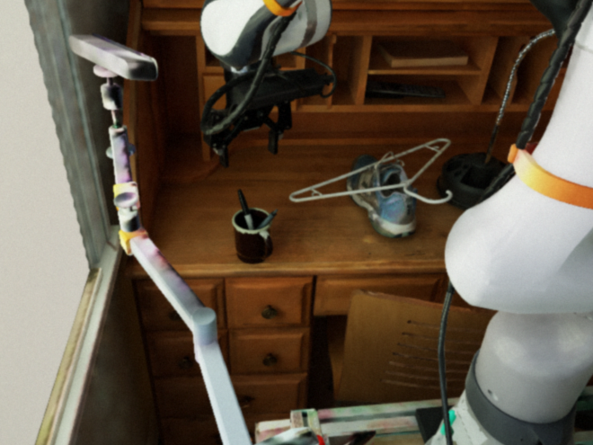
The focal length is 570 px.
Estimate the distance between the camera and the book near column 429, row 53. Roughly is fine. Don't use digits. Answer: One hundred twenty-seven centimetres
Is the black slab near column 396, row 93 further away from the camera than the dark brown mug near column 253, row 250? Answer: Yes
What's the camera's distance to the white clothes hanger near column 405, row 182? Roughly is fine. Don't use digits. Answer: One hundred fourteen centimetres
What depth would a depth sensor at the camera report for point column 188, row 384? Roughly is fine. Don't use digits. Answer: One hundred twenty-nine centimetres
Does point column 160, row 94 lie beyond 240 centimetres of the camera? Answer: No
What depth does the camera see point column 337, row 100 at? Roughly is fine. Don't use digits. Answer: One hundred thirty centimetres
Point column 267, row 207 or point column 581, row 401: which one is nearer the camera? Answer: Point column 581, row 401
